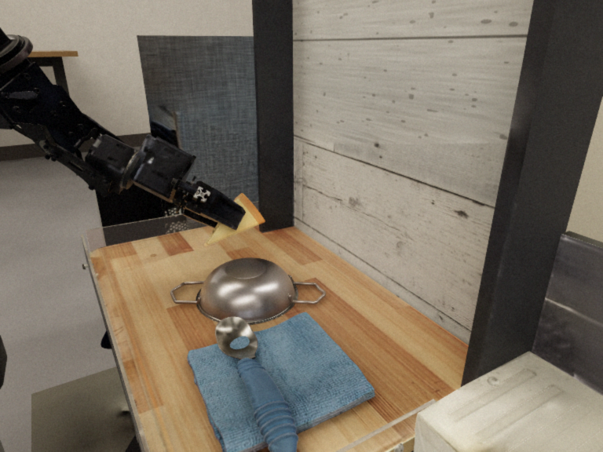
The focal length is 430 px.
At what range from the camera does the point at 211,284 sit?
39.0 centimetres

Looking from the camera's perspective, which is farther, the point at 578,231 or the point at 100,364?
the point at 100,364

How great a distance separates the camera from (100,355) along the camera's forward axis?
1.11 metres

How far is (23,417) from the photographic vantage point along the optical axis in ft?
3.04

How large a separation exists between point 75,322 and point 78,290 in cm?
19.3

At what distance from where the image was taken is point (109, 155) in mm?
374

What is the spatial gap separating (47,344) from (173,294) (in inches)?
37.90

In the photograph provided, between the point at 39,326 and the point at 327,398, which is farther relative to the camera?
the point at 39,326

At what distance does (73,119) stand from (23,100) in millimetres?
44

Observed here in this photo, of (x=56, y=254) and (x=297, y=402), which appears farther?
(x=56, y=254)

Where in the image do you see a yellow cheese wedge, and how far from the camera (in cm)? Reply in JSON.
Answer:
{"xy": [253, 213], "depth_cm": 39.9}

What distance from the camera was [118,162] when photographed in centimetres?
37.5

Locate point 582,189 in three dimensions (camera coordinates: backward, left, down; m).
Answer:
(-0.770, -0.500, -0.065)

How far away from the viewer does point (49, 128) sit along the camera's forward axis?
1.139ft

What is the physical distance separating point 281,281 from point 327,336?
7.5 cm

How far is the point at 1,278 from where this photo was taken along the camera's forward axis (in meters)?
1.48

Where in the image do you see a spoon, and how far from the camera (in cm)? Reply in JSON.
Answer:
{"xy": [272, 425], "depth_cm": 25.1}

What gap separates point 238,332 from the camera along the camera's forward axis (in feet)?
1.14

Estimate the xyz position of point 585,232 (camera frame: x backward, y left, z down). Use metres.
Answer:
(-0.780, -0.513, 0.012)

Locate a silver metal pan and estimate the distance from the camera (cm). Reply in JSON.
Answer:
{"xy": [230, 296], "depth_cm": 37.5}
